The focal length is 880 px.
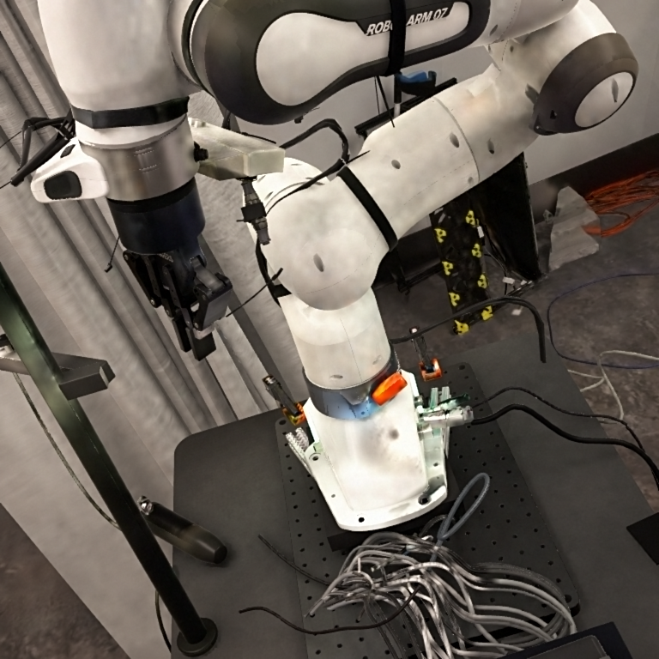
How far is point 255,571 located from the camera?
112.4cm

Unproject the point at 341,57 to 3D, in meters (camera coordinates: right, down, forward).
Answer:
(0.008, -0.195, 0.627)

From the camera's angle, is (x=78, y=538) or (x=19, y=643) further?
(x=19, y=643)

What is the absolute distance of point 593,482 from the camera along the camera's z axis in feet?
3.582

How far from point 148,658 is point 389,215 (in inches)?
53.36

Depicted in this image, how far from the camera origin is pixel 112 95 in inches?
25.08

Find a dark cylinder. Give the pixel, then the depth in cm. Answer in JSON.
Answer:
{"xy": [190, 541], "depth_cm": 114.5}

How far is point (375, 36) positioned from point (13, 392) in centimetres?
110.0

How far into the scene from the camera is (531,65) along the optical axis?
87.3cm

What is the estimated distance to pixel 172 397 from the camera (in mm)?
1618

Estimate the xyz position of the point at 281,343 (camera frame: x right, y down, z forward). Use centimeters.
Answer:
(-9.3, 2.8, 171.9)

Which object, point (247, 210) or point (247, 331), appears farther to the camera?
point (247, 331)

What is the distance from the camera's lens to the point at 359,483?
104.3 cm

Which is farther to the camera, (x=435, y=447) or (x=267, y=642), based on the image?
(x=435, y=447)

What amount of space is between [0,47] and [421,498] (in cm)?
86.0

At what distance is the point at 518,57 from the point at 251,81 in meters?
0.392

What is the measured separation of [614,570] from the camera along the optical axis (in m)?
0.986

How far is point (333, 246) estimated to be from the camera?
34.23 inches
